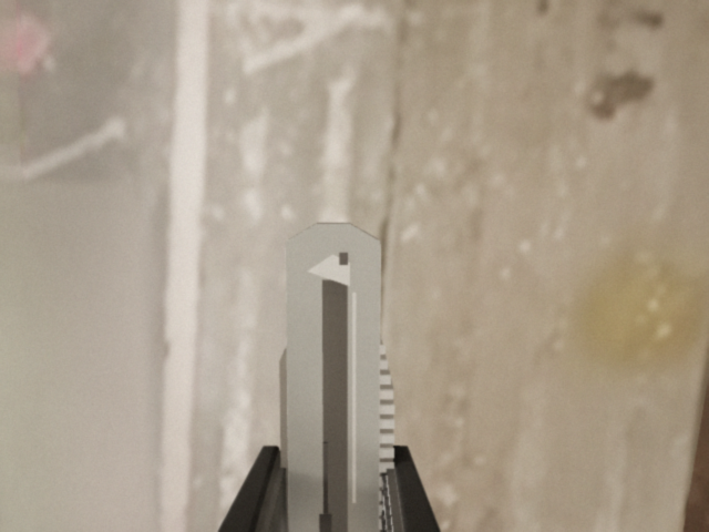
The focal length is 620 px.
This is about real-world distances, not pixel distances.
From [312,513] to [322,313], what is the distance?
0.05 metres

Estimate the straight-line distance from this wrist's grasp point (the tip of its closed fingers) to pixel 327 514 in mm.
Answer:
11

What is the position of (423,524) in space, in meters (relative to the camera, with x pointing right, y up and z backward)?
(0.014, -0.052, -0.125)

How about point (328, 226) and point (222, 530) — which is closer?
point (222, 530)

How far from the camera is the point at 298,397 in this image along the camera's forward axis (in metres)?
0.15

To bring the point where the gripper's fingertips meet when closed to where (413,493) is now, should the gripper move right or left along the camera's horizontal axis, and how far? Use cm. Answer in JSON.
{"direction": "right", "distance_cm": 1.8}

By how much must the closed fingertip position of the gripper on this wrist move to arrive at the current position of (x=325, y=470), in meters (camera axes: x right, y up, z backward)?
(-0.002, 0.009, 0.012)

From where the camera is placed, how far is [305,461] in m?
0.15

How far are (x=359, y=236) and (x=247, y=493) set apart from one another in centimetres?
6.3

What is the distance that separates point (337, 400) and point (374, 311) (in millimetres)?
26

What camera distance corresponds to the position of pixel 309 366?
149 millimetres

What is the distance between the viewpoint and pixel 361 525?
0.15 m

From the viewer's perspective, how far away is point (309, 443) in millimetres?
151

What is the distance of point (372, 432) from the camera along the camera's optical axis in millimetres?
151

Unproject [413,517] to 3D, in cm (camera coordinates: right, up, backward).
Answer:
(1.2, -5.2, -12.8)

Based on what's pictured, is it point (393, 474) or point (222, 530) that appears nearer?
point (222, 530)

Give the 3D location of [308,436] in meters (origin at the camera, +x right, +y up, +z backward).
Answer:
(-0.011, -0.041, -0.151)

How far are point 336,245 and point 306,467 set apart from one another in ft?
0.18

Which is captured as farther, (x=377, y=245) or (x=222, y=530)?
(x=377, y=245)

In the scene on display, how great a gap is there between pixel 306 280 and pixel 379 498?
5.7 centimetres

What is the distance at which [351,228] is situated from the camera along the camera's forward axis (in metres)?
0.14

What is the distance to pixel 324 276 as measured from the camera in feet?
0.48

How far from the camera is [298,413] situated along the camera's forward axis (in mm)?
150

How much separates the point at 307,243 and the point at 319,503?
0.06 m
